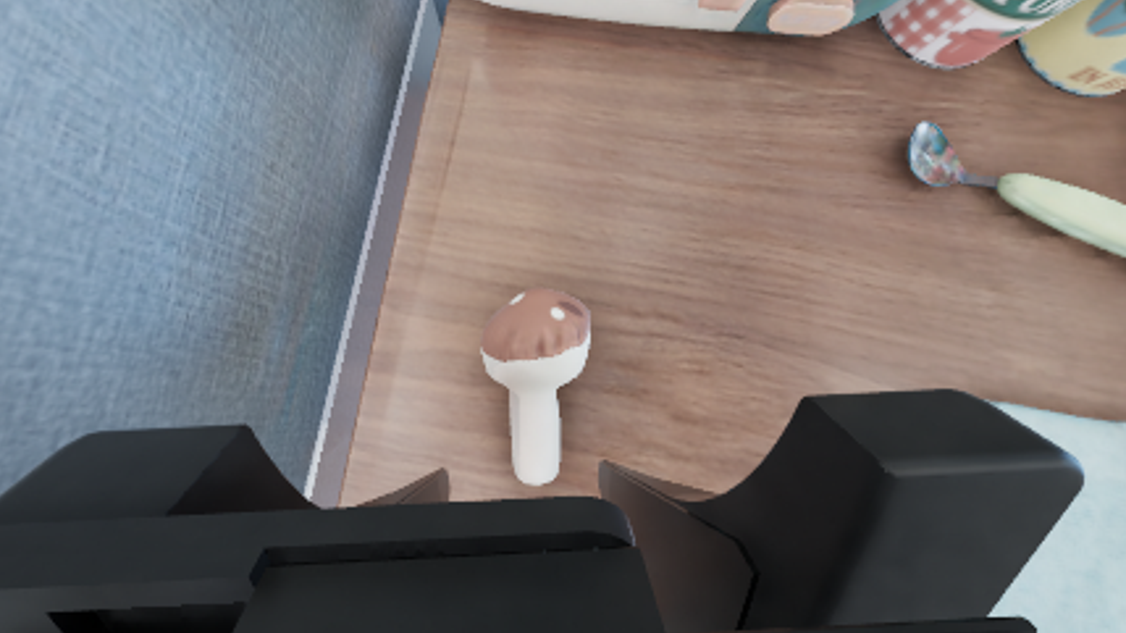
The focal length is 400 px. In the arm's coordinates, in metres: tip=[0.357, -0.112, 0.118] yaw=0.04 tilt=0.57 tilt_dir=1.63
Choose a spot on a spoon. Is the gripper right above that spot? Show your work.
Spoon: pixel (1082, 206)
Spot straight below the gripper: (523, 457)
Offset right in the picture ≈ 0.267 m
Offset up in the picture ≈ 0.096 m
Picture right, in the arm's axes = (cos(yaw), sin(yaw)) = (cos(0.04), sin(0.04)) = (0.999, 0.040)
Picture up, in the arm's axes = (-sin(yaw), cos(yaw)) = (-0.040, 0.999)
Move = offset right × picture right + offset up × picture up = 0.267 × (0.999, 0.040) + 0.096 × (-0.040, 0.999) = (0.263, 0.107) m
Goal = tip + move = (0.357, -0.112) + (0.263, 0.107) = (0.620, -0.005) m
Length of the move = √(0.263² + 0.107²) = 0.284 m
Lined up (within 0.02 m)? 0.284 ≥ 0.02, so no
